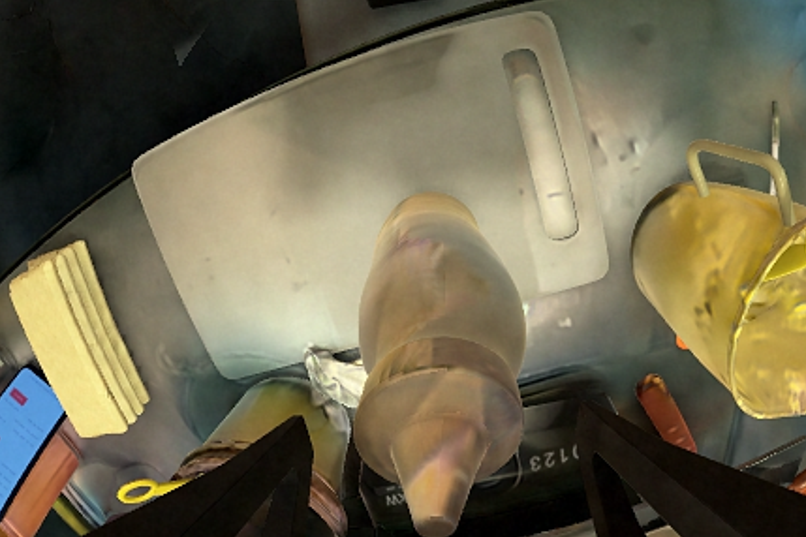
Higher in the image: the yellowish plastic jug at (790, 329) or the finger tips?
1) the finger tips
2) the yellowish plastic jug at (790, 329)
2) the yellowish plastic jug at (790, 329)
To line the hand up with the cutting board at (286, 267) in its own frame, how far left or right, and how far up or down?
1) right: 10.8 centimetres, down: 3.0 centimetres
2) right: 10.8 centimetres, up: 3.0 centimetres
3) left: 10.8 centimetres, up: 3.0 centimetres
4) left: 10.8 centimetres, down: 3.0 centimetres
4) left: 10.8 centimetres, down: 3.0 centimetres
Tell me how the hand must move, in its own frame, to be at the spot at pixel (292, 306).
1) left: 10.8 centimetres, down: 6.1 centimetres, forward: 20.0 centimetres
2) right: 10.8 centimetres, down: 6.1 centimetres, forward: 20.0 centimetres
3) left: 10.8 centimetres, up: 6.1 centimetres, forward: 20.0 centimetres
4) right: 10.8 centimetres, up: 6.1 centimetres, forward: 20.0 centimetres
1) left: 10.8 centimetres, down: 6.1 centimetres, forward: 20.0 centimetres
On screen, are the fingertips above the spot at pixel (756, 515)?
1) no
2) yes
2) yes
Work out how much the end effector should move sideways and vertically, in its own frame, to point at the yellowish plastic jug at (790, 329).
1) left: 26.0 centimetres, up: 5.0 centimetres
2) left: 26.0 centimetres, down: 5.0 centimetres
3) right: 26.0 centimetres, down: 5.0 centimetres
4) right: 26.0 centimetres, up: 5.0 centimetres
3) right: 26.0 centimetres, down: 5.0 centimetres
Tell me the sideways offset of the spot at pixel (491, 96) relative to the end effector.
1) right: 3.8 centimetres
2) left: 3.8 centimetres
1) right: 3.8 centimetres
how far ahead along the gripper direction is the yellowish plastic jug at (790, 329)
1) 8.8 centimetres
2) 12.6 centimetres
2) 12.6 centimetres
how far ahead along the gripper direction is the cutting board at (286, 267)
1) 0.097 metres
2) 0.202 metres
2) 0.202 metres
